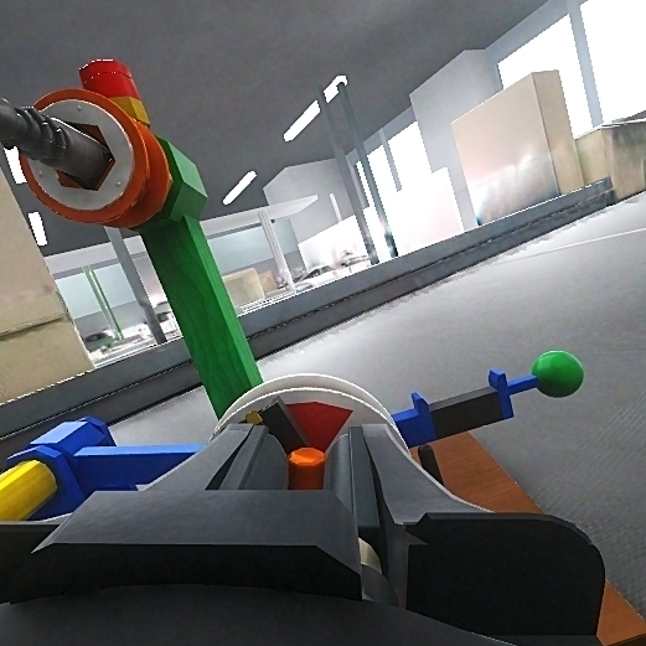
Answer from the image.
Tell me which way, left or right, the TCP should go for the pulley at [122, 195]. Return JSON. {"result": "left"}
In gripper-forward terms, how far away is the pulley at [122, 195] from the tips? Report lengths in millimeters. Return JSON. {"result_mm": 8}
